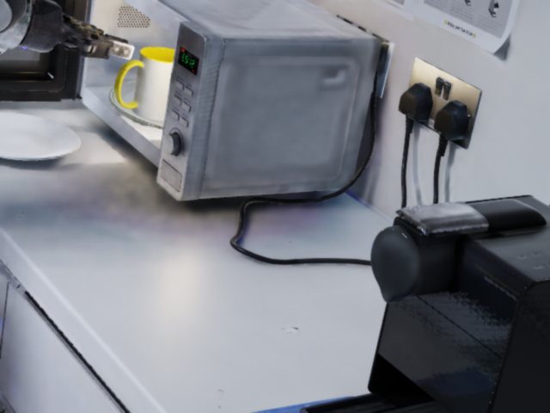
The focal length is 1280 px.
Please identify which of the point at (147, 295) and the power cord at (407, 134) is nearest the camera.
The point at (147, 295).
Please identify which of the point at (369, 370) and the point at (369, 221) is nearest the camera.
The point at (369, 370).
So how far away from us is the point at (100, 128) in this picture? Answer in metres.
About 2.05 m.
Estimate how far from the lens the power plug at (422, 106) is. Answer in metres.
About 1.79 m.
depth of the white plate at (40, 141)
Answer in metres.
About 1.93 m.
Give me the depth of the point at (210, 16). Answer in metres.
About 1.79 m.
